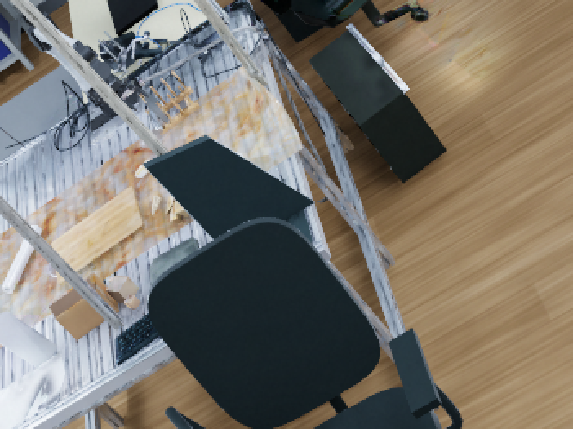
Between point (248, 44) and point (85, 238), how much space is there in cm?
86.8

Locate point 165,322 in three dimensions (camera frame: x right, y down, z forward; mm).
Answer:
(-305, 272, 3787)

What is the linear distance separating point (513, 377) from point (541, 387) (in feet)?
0.357

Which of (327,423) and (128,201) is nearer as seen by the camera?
(327,423)

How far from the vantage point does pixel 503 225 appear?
489.8 cm

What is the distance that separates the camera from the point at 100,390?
13.868 feet

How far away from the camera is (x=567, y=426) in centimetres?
419.9

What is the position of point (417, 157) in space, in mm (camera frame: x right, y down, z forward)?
(456, -200, 5297)

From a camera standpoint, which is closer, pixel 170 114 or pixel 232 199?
pixel 232 199

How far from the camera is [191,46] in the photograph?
524.8 cm

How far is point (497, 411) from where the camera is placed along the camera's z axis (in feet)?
14.362

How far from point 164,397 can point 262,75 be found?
1249 millimetres

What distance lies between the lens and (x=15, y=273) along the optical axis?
15.837ft

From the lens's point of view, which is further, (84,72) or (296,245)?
(84,72)

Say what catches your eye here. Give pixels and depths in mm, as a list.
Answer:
- keyboard [146, 328]: 4239 mm
- wooden cutting board [88, 237]: 4752 mm
- flat black rectangle [133, 5]: 5751 mm

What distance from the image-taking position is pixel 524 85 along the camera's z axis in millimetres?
5326

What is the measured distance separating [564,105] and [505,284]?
767 mm

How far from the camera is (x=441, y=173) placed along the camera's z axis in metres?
5.256
